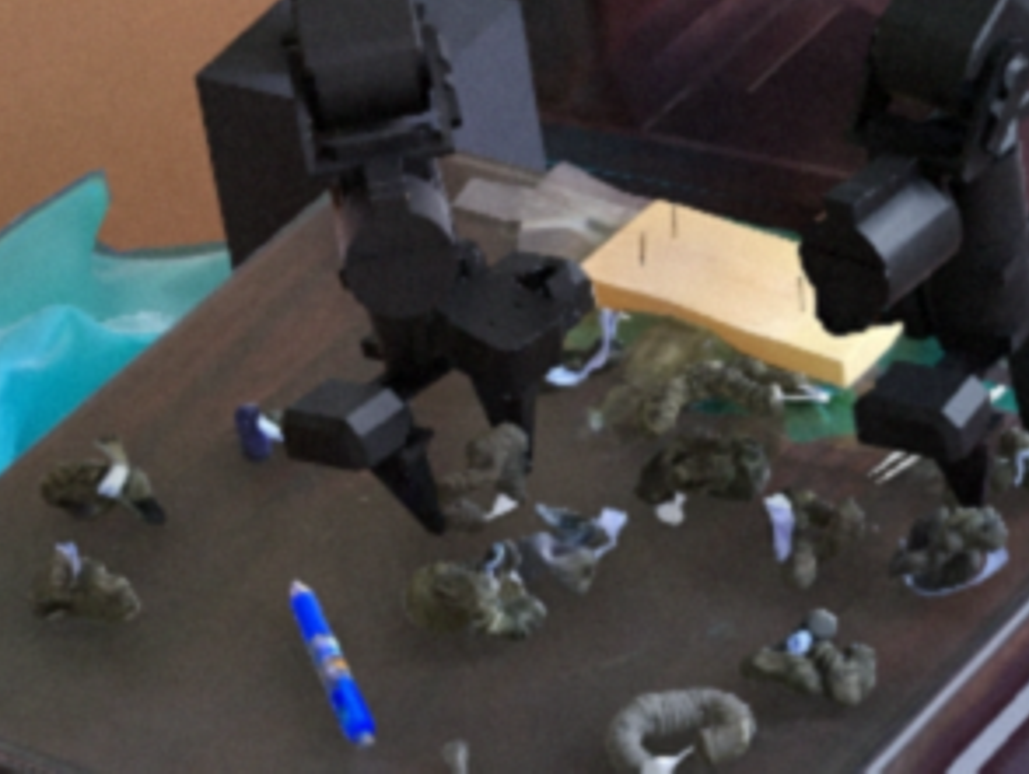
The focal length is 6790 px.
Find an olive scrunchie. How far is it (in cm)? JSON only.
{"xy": [691, 383], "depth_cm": 361.9}
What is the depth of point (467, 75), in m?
3.99
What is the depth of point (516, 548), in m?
3.50
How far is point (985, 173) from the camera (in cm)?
338.6
